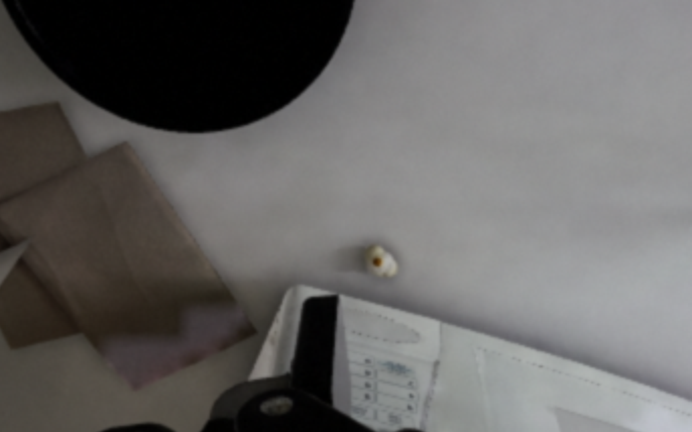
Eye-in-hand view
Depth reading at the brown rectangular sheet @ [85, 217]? 527 millimetres.
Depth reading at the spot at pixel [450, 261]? 541 millimetres.
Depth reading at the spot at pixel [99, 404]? 603 millimetres.
